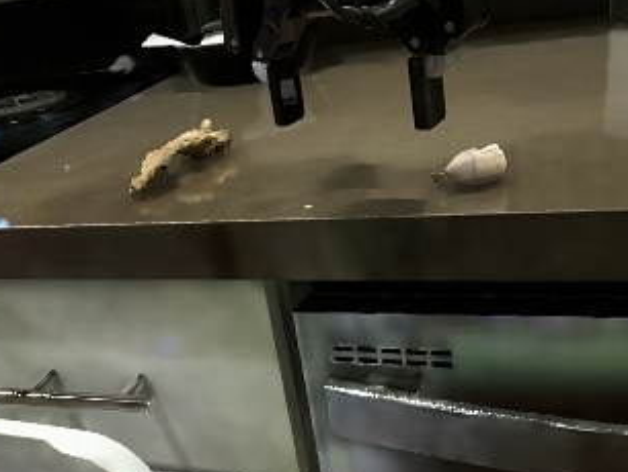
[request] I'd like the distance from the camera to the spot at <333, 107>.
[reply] 63.3 cm
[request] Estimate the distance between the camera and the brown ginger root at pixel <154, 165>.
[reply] 47.9 cm
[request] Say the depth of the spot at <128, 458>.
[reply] 38.7 cm
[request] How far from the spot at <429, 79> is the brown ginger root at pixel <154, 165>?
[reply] 21.1 cm
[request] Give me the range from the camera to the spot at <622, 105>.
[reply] 50.6 cm
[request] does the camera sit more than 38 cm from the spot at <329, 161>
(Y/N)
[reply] Y
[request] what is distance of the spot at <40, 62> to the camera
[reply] 102.9 cm
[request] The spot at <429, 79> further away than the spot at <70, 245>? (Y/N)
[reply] N
